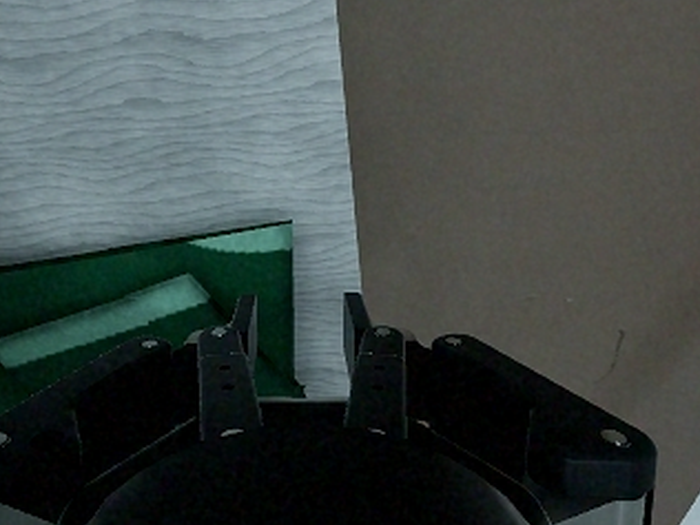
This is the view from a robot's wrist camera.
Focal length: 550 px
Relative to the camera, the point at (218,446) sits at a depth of 2.8 inches.
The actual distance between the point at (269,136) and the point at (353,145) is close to 4.4 inches.
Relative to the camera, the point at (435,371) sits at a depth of 6.1 inches.
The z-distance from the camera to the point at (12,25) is 6.1 inches.
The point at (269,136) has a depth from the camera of 7.3 inches.
